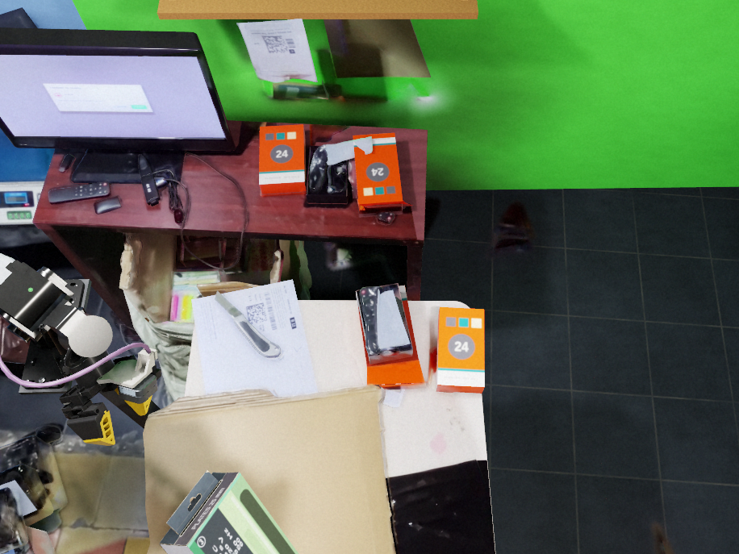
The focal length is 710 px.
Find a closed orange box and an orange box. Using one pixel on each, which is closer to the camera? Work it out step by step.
Closed orange box: pixel (287, 160), depth ≈ 166.1 cm
Orange box: pixel (468, 326), depth ≈ 143.6 cm
Compare the depths: 143.6 < 166.1
Closer: orange box
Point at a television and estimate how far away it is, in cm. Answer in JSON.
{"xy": [43, 79], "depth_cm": 145.5}
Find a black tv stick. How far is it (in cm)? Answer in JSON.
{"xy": [145, 171], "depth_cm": 165.4}
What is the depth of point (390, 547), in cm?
126.7
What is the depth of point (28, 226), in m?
2.00
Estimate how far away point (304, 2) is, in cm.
151.6
